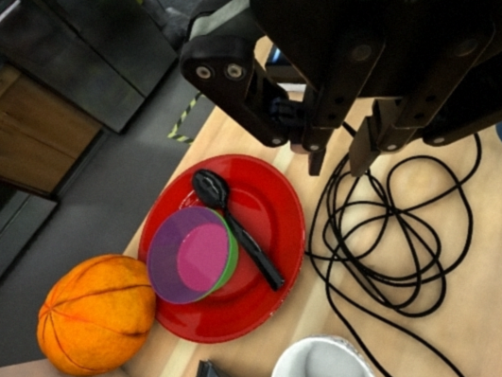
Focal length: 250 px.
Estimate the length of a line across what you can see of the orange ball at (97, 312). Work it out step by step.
Real size ≈ 12.6 cm
Edges: (66, 275), (133, 355)
Apparent size = √((133 − 66)² + (355 − 275)²) = 104 px
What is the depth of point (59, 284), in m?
0.299
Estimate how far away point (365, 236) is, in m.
0.305
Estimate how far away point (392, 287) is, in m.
0.275
